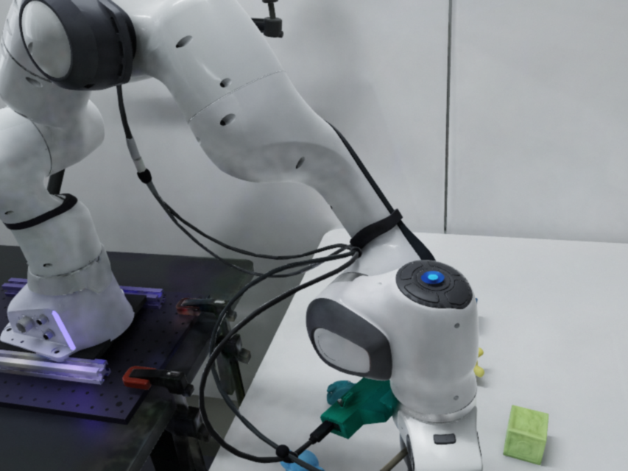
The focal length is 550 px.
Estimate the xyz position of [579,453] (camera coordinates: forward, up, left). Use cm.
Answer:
(81.3, -32.8, -39.9)

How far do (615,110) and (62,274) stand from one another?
1119mm

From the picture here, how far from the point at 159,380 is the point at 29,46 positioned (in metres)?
0.50

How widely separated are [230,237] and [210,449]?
28.69 inches

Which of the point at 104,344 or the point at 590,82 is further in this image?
the point at 590,82

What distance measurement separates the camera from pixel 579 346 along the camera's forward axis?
1.01 meters

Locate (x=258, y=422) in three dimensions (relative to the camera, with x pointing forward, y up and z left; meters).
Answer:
(0.927, -0.316, 0.094)

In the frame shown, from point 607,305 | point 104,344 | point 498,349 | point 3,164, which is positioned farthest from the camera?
point 607,305

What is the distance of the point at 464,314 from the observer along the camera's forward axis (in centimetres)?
48.3

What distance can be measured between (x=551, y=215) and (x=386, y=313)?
0.95 metres

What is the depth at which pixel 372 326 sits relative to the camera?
1.706 feet

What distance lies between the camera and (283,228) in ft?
5.03

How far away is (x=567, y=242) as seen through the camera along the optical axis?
4.314 feet

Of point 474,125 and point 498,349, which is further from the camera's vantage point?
point 474,125

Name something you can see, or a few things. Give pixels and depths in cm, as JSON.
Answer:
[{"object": "light green block", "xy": [521, 426], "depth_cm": 80.0}]

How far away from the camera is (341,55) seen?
4.087 feet

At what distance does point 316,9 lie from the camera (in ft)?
3.97

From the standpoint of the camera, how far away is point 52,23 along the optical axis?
0.49m
